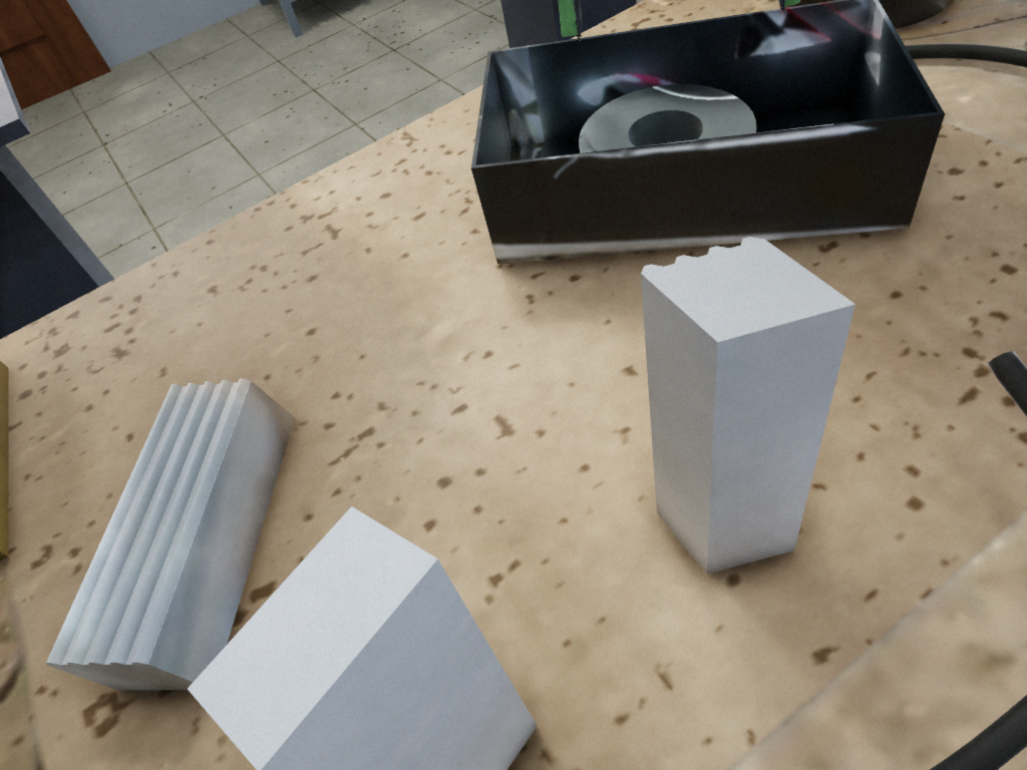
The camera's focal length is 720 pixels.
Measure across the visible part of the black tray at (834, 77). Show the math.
True size ≈ 19.0 cm
Edges: (474, 149), (941, 108)
Size in the image = sqrt((941 - 474)^2 + (149 - 108)^2) = 469 px
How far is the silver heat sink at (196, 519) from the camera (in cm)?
24.7
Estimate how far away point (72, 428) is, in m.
0.326
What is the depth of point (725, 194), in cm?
30.1
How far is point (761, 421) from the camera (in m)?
0.170
